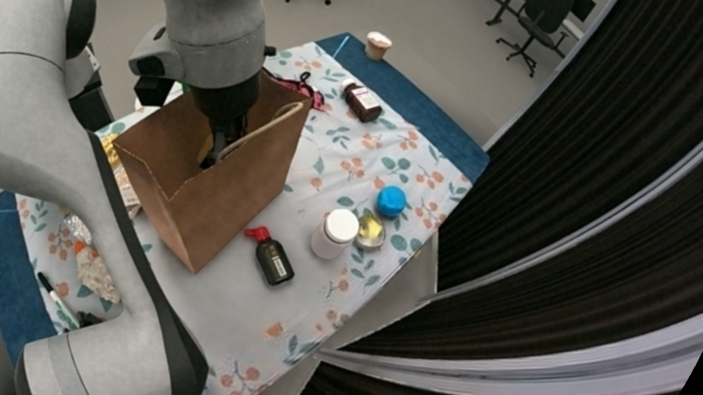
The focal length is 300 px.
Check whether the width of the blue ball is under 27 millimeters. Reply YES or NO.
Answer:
NO
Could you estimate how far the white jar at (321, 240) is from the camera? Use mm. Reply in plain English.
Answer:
I'd estimate 462 millimeters.
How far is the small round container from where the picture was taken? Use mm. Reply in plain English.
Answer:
Roughly 521 millimeters from the viewpoint.
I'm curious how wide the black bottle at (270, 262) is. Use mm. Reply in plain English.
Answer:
It's about 48 millimeters across.
